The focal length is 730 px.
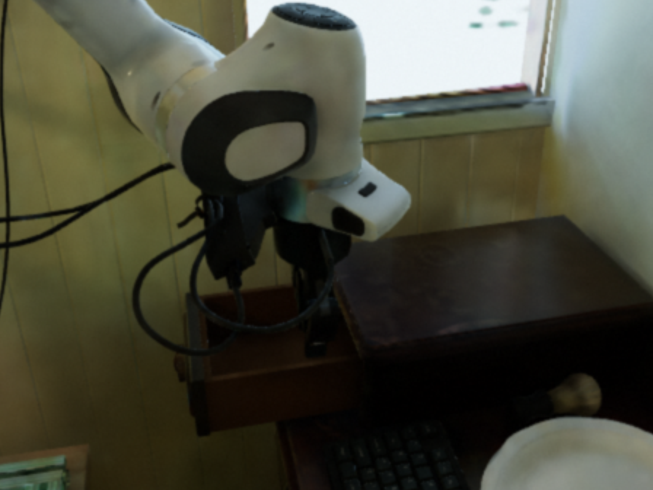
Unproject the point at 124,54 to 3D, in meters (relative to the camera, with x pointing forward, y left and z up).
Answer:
(0.575, 0.162, 0.152)

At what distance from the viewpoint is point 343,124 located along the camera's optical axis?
583 mm

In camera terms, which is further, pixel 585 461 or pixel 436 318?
pixel 436 318

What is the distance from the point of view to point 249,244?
0.60 metres

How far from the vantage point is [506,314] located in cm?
86.2

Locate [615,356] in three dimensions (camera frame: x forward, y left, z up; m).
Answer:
(0.904, -0.358, -0.137)

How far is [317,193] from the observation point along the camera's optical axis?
61.0 cm

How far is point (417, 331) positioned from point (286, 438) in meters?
0.20

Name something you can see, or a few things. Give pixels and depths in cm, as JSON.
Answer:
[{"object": "shaving brush", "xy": [586, 390], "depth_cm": 86.1}]

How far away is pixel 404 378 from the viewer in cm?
84.7

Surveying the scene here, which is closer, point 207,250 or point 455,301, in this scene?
point 207,250

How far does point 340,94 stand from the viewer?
1.855ft

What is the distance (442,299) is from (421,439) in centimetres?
16.9

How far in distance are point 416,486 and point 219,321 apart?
34.7 centimetres

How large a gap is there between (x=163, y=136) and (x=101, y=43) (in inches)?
3.60

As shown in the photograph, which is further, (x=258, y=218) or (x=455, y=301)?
(x=455, y=301)

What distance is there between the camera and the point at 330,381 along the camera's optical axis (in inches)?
33.93

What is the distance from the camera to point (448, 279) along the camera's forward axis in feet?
3.04
